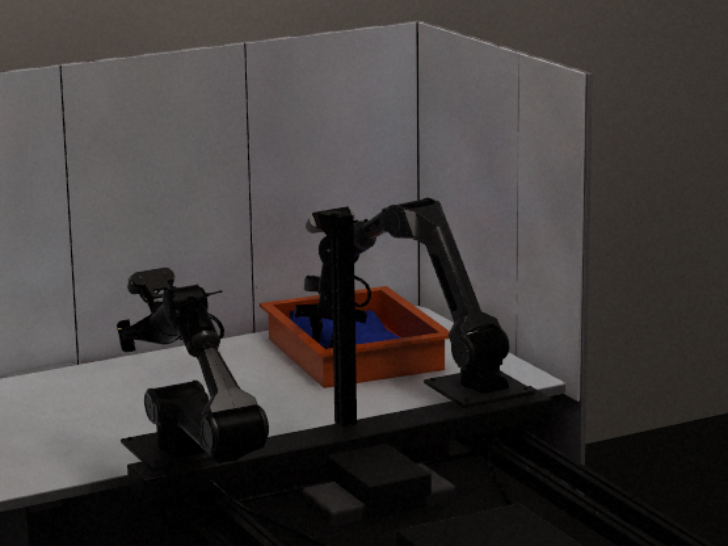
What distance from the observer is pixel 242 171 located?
14.614ft

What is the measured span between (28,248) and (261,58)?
61.9 centimetres

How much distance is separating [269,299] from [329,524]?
3.361ft

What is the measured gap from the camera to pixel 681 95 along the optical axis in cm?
572.2

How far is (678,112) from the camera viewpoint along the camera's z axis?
5733 mm

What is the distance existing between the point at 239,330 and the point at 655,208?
1635 mm

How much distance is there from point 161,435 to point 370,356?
685 mm

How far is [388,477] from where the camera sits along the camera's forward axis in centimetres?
364.0

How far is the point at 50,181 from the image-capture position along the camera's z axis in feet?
13.97

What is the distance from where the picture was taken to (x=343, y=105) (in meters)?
4.53

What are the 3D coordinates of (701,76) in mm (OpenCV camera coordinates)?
(886, -516, 5737)

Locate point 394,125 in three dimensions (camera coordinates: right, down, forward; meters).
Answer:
(0.064, -0.314, 4.600)

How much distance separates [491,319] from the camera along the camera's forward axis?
3.98m

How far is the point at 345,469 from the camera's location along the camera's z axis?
3676 millimetres

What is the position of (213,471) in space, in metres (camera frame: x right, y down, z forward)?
(-0.256, 0.337, 3.641)

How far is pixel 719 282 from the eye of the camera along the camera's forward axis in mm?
5948

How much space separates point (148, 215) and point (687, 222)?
1.96 metres

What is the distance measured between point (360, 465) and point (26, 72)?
108.4 cm
